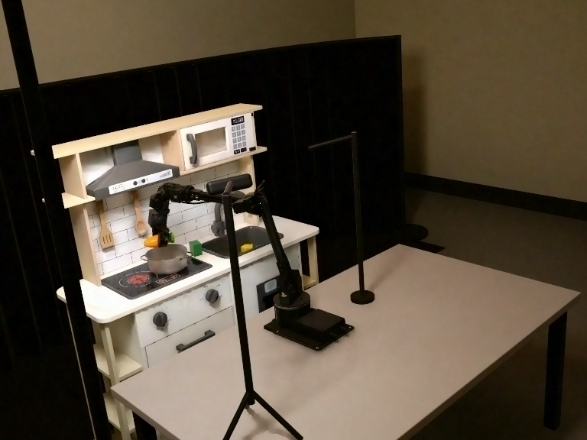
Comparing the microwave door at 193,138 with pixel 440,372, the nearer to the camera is pixel 440,372.
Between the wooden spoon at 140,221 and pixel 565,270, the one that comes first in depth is the wooden spoon at 140,221.
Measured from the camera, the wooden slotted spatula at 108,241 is 1.9 meters away.
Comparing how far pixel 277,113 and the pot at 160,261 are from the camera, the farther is pixel 277,113.
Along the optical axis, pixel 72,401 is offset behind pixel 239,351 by 0.6 meters.
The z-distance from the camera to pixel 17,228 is 2.5 meters.
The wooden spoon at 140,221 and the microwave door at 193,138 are 0.3 meters apart.
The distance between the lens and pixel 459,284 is 2.0 meters.
